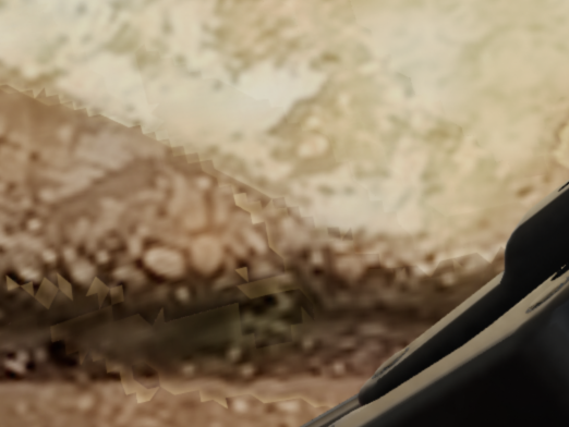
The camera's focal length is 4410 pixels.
3D dist point (547, 216) to point (378, 389) - 3 cm
range point (543, 200) to point (568, 266) - 3 cm
real distance point (434, 338) to point (547, 248) - 2 cm
viewer distance to point (543, 200) - 51 cm
camera-to-point (442, 334) distance - 51 cm
point (547, 216) camera distance - 50 cm
point (547, 248) distance from lens - 50 cm
